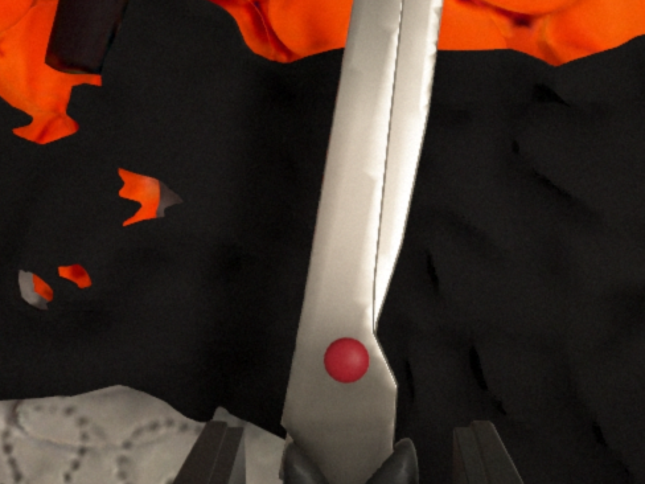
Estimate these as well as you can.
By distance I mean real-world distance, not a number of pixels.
straight-line distance the spot at pixel 172,109 to the spot at pixel 290,316 - 6 centimeters
camera proximity the spot at pixel 172,109 vs the spot at pixel 331,237 - The spot at pixel 331,237
lens-to-spot at pixel 372,206 distance - 16 centimeters
